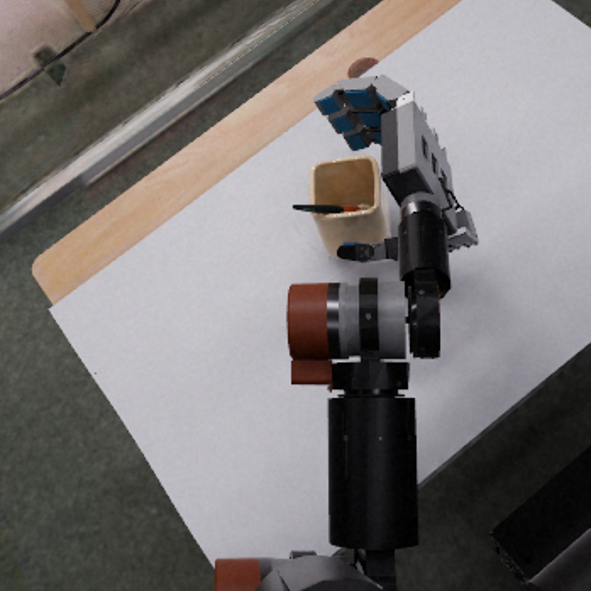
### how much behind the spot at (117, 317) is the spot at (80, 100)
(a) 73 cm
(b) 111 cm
b

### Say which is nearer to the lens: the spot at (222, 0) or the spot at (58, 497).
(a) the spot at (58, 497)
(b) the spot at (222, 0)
a

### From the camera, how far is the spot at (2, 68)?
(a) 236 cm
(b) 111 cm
a

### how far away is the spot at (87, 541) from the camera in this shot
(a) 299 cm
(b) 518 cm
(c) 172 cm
c

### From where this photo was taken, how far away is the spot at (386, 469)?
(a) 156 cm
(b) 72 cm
b

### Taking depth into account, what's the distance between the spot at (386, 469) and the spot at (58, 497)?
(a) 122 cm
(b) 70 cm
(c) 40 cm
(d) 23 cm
a

